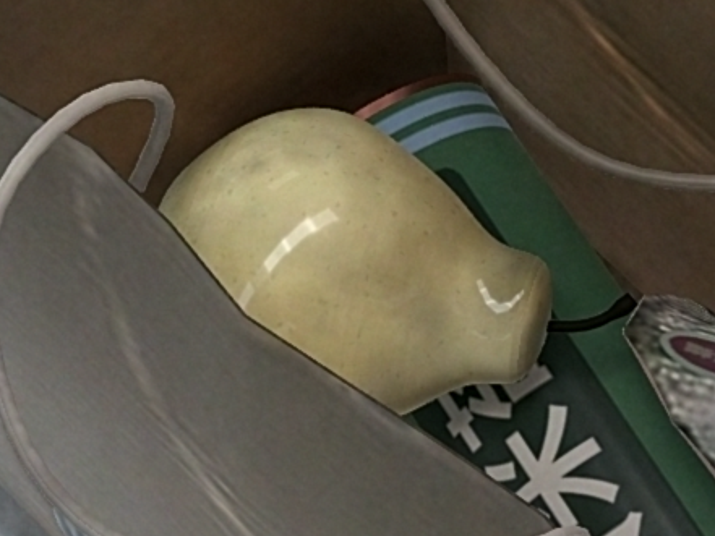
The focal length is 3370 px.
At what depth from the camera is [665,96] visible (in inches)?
29.77

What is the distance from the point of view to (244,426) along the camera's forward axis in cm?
61.4

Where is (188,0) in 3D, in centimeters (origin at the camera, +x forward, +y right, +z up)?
(73.3, -3.7, 5.8)

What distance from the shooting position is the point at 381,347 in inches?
29.63

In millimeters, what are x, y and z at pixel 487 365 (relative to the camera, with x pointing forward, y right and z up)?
(763, 29, -22)

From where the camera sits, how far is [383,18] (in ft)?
2.66

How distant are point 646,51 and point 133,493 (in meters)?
0.15

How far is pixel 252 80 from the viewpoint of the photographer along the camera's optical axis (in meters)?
0.79

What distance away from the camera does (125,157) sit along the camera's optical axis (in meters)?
0.77

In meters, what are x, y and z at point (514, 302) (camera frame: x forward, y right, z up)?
(0.758, 0.035, -0.008)

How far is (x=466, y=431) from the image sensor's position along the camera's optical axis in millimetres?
797

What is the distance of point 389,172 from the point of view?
763 mm

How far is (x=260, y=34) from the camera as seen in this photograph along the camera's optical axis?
2.534 feet
